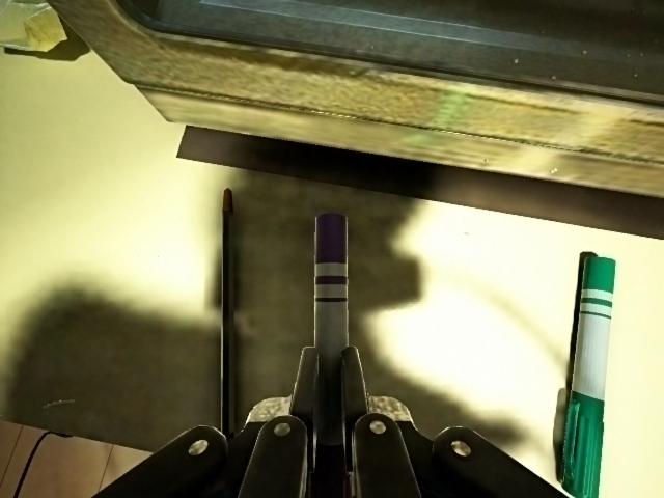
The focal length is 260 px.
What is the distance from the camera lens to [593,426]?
0.487ft

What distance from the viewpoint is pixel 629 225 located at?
0.183 m

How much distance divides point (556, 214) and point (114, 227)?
1.018ft

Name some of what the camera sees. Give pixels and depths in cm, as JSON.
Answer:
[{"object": "dark pencil", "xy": [225, 375], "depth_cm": 15.9}, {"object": "green marker", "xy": [591, 380], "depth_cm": 15.4}]

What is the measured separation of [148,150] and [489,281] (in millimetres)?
260

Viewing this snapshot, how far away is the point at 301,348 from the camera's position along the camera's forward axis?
16.9cm

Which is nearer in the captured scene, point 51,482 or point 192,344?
point 192,344

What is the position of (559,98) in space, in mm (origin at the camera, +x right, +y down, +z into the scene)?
(89, -59, 103)

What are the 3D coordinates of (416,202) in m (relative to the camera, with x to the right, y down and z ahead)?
(0.060, -0.033, 0.188)

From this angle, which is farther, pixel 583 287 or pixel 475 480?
pixel 583 287

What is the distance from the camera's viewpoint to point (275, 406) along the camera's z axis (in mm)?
80

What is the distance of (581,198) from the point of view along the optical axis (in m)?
0.187

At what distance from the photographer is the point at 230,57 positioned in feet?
0.357

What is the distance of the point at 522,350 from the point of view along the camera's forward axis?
169 millimetres

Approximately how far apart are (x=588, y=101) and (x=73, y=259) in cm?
29.5

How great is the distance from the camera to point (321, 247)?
0.112 m

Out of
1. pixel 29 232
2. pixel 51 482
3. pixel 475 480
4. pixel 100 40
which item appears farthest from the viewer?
pixel 51 482

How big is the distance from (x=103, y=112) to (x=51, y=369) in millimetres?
184
